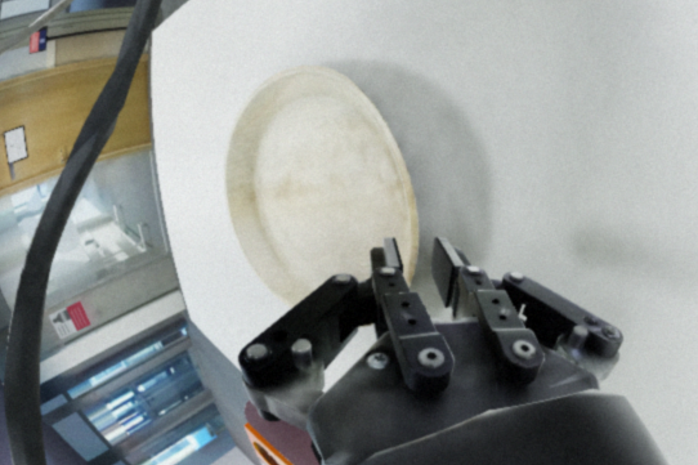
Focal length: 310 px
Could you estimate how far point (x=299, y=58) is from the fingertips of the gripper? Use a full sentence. The straight-line distance between the gripper tips and point (x=299, y=58) is 21.4 cm.
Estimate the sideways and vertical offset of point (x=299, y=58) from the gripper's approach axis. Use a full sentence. The in-plane displacement from the gripper axis to point (x=299, y=58) amounts to 8.4 cm to the left and 13.2 cm up.
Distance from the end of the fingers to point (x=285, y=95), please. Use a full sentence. Point (x=285, y=95) sits 20.0 cm from the gripper's fingertips.
